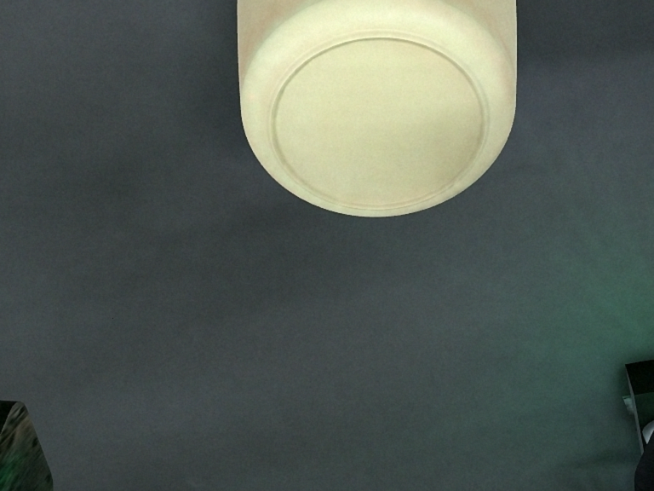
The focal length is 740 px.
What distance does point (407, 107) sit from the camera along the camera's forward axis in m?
0.147

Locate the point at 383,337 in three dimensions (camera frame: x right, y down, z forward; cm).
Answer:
(2.6, 4.3, 34.4)

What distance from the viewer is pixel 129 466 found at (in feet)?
1.475

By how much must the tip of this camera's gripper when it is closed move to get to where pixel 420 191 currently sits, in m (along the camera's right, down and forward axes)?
(0.017, -0.032, 0.050)

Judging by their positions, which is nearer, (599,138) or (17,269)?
(599,138)

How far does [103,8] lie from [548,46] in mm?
138

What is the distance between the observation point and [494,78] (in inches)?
5.60

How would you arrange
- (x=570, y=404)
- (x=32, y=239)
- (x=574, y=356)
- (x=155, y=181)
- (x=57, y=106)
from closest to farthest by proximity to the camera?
(x=57, y=106) → (x=155, y=181) → (x=32, y=239) → (x=574, y=356) → (x=570, y=404)

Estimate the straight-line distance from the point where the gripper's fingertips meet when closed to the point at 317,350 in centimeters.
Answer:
24.2

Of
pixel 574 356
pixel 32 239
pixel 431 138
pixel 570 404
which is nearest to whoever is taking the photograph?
pixel 431 138

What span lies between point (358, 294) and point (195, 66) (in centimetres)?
12.7

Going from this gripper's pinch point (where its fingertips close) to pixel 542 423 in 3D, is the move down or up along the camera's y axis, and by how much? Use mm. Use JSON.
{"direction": "down", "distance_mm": 75}

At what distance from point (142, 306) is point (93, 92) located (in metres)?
0.116

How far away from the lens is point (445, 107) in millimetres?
147

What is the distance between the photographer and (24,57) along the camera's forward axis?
239 millimetres

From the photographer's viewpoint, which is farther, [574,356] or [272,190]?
[574,356]

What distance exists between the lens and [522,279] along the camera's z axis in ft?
1.018

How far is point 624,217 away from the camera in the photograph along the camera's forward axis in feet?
0.926

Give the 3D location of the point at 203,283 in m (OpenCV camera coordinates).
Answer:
(-0.053, 0.016, 0.320)

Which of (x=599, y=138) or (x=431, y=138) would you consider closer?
(x=431, y=138)

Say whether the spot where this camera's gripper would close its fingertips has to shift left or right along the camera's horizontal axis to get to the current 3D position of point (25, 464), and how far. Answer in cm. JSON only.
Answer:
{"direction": "left", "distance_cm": 4.4}

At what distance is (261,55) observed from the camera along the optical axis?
0.142 m

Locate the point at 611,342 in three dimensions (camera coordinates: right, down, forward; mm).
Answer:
(132, 45, 340)

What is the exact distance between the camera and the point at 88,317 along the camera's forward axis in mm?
341

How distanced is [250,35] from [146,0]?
3.49 inches

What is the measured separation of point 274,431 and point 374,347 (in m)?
0.098

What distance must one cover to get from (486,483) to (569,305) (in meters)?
0.175
